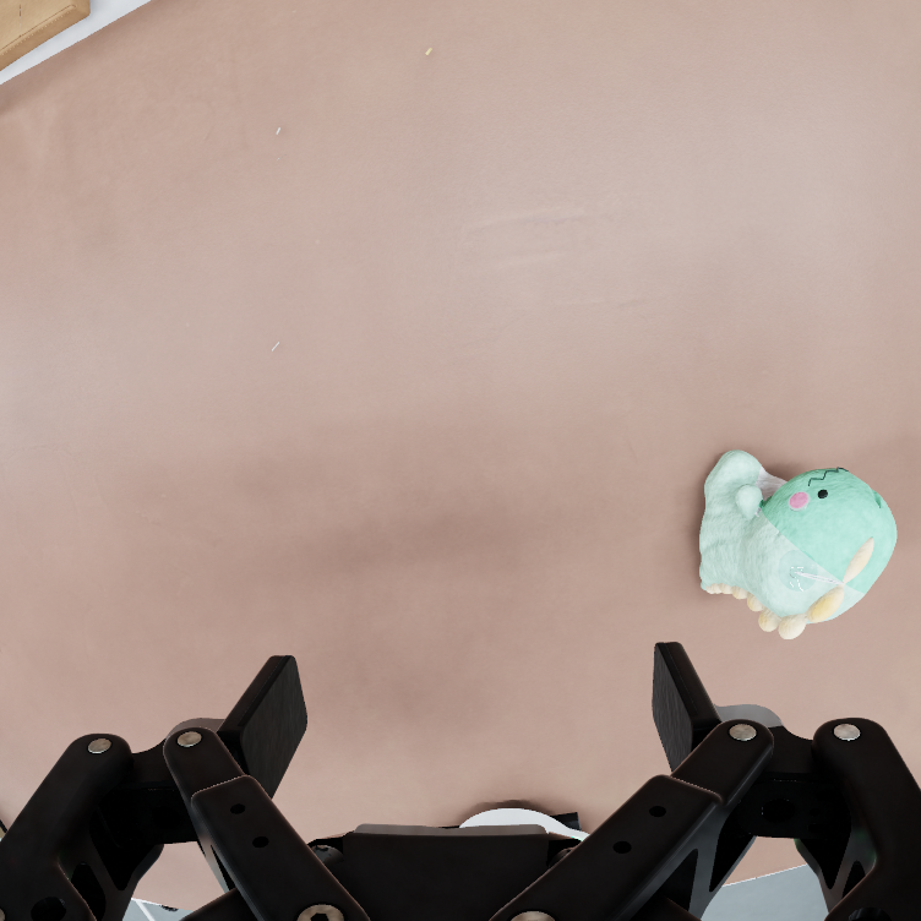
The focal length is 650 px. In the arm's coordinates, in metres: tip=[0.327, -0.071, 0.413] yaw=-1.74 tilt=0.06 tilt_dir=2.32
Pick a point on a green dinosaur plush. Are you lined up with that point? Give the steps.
Green dinosaur plush: pixel (793, 557)
Spot straight below the gripper: (520, 404)
Offset right in the image ≈ 0.193 m
Offset up in the image ≈ -0.087 m
Image right, in the arm's axes = (cos(yaw), sin(yaw)) = (cos(-1.74), sin(-1.74)) = (-0.168, -0.986)
Image up, in the arm's axes = (-sin(yaw), cos(yaw)) = (0.986, -0.168)
Move = offset right × image right + offset up × image up = 0.193 × (-0.168, -0.986) + (-0.087) × (0.986, -0.168) = (-0.118, -0.176) m
Target = tip + move = (0.327, -0.071) + (-0.118, -0.176) = (0.209, -0.247) m
Distance to move = √((-0.118)² + (-0.176)²) = 0.212 m
Lined up (within 0.02 m)? 0.212 ≥ 0.02, so no
